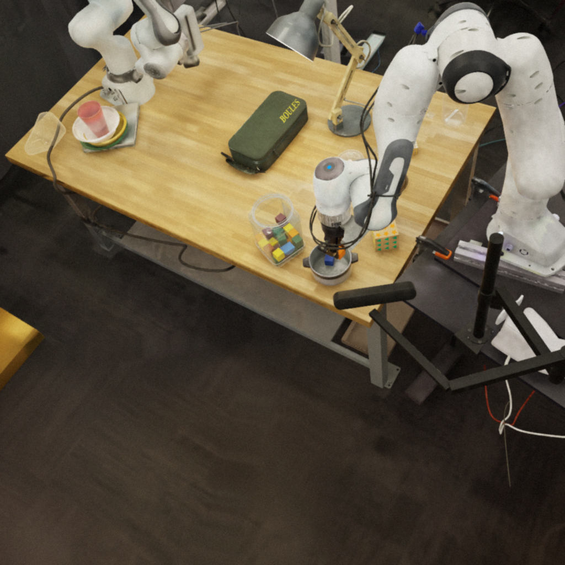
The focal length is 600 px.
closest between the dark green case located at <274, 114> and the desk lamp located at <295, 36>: desk lamp
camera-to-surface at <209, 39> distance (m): 2.45
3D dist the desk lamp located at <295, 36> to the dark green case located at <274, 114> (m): 0.43
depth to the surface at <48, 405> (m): 2.55
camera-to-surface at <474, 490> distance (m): 2.12
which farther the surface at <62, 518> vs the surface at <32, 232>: surface at <32, 232>
